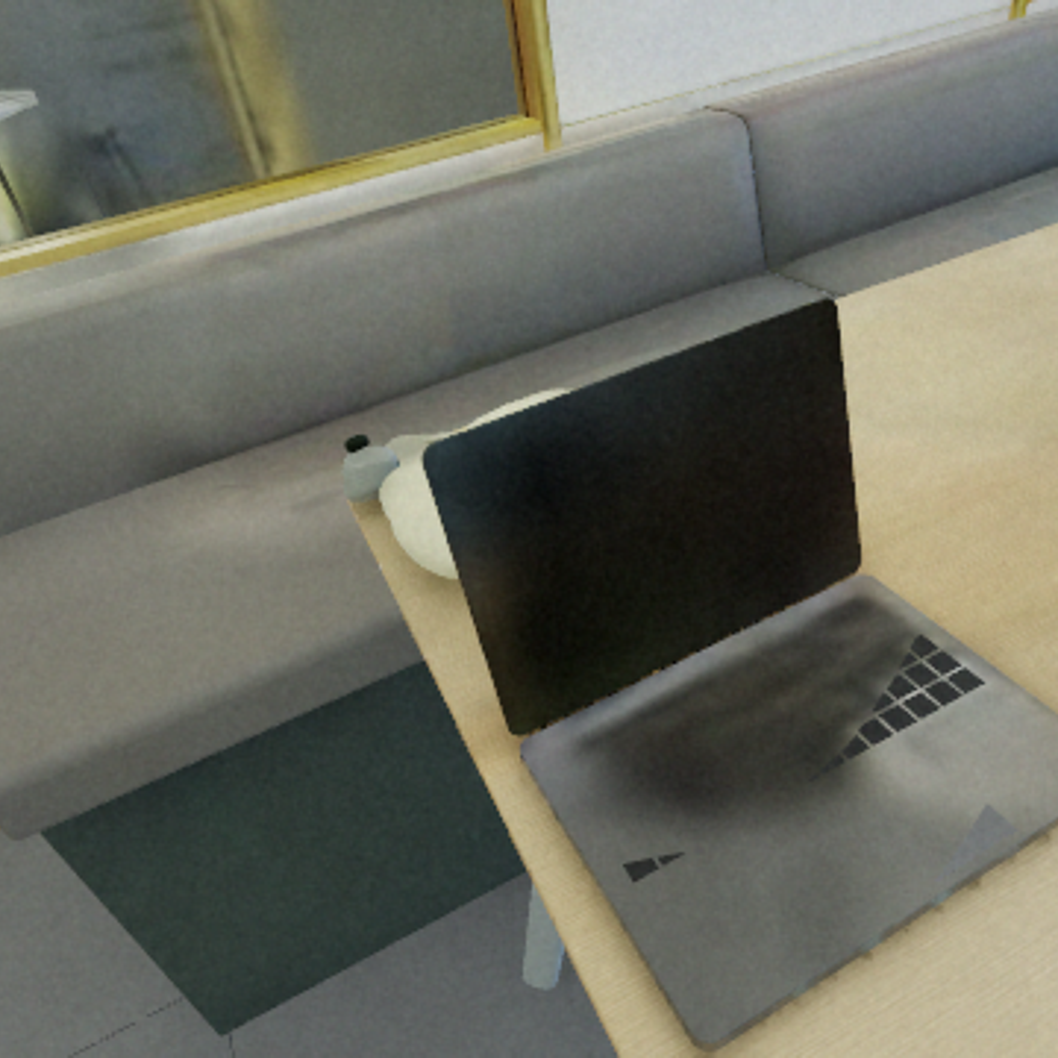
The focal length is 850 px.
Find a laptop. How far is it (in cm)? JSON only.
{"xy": [721, 465], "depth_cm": 54.5}
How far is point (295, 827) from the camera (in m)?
1.274
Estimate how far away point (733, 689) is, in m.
0.552
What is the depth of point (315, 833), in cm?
130.1
